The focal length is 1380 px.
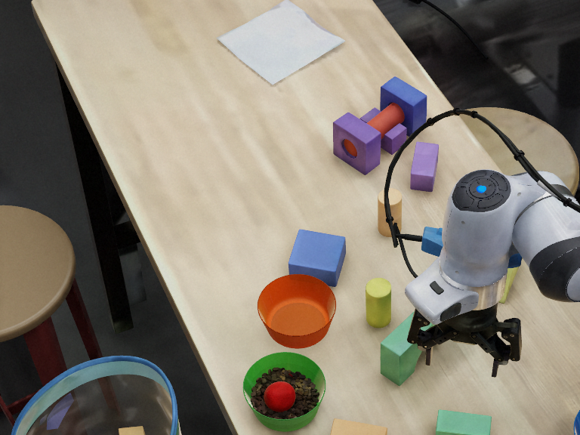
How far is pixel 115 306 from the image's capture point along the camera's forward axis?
3.302 m

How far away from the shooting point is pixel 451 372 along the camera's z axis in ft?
6.686

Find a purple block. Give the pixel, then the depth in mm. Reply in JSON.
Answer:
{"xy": [371, 136], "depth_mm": 2271}

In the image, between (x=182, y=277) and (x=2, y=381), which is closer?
(x=182, y=277)

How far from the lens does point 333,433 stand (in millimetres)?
1928

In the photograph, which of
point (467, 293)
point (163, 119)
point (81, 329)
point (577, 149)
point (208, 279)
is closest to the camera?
point (467, 293)

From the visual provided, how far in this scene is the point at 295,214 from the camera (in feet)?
7.433

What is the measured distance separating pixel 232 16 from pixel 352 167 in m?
0.464

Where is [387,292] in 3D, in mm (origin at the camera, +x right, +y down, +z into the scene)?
(144, 112, 2049)

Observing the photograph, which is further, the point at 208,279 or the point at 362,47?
the point at 362,47

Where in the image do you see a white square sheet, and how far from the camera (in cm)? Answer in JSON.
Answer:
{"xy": [276, 51], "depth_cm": 253.6}

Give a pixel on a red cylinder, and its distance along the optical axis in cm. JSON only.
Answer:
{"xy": [386, 118], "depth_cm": 233.2}

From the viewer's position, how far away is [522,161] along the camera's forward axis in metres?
1.699

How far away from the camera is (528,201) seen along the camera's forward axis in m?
1.696

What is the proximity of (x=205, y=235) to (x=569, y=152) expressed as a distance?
890 millimetres

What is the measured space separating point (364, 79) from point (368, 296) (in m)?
0.563

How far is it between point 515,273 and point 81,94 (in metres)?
0.859

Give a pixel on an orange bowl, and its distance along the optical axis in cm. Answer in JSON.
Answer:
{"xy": [305, 322], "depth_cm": 210.6}

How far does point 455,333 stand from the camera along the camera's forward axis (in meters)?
1.839

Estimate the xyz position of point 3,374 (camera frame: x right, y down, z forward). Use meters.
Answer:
(-0.688, 0.378, 3.308)

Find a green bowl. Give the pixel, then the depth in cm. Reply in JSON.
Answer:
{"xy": [275, 359], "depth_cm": 201.8}

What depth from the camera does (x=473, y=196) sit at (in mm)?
1664
